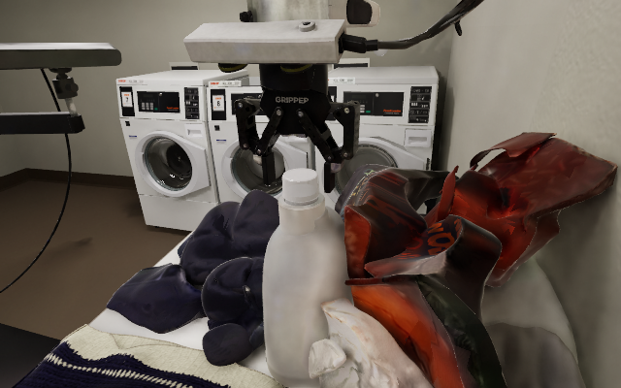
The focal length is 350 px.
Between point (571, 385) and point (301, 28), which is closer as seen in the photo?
point (301, 28)

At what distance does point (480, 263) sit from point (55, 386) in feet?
1.936

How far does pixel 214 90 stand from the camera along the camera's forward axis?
2195 mm

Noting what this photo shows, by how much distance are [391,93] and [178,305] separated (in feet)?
5.427

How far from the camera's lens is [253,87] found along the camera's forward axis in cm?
212.7

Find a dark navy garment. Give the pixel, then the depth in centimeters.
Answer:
(164, 305), 62.6 centimeters

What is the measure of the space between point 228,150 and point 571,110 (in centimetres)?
196.0

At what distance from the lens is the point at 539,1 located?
707 mm

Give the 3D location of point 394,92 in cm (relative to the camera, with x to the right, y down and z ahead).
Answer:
(46.0, -55.6, 192.3)

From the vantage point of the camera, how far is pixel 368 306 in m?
0.428

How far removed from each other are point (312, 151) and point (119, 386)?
184.3cm

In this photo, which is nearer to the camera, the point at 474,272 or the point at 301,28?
the point at 301,28

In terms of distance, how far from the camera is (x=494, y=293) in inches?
20.49

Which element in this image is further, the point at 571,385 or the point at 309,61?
the point at 571,385

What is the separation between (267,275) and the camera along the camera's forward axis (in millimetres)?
433

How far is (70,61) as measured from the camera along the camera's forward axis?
0.545m

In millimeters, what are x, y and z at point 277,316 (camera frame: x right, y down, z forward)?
(-40, 148, 424)

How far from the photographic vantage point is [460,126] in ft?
5.383
